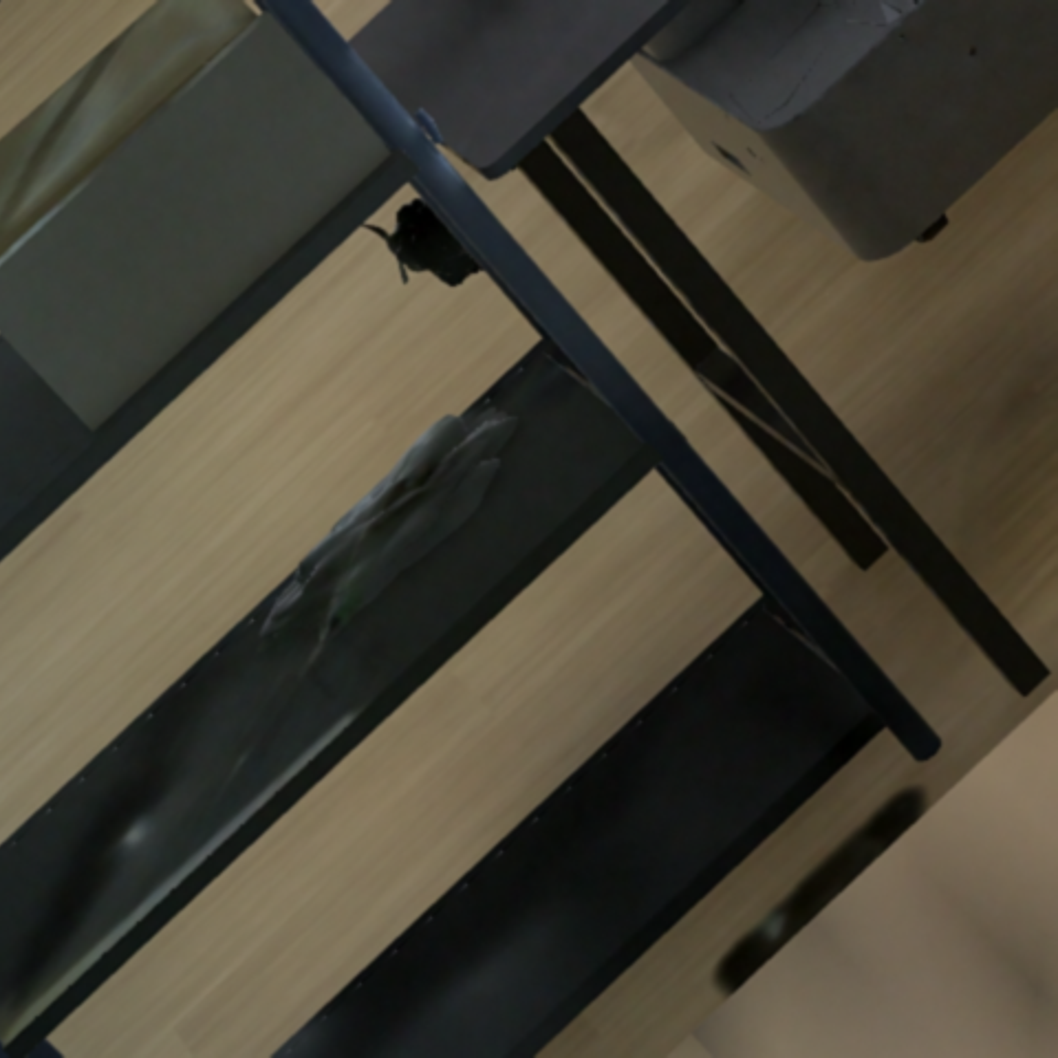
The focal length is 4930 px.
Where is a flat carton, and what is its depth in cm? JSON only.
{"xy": [210, 175], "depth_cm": 396.4}
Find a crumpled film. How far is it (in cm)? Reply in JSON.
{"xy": [450, 463], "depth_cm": 434.8}
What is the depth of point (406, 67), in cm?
425.5
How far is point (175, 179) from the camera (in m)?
3.955
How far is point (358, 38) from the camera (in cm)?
436.1
